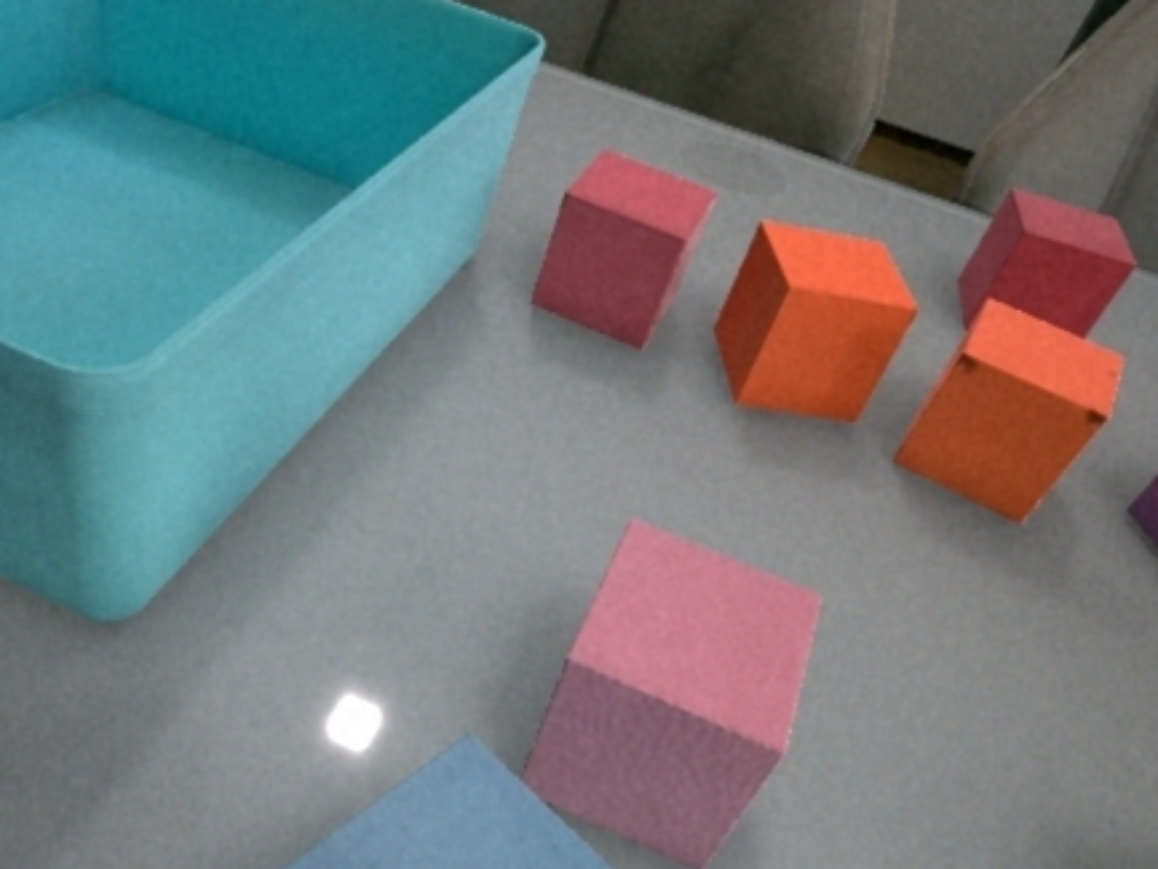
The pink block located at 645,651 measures fifty-seven millimetres across.
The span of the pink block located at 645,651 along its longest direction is eighty-five millimetres.
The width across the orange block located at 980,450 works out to sixty-six millimetres.
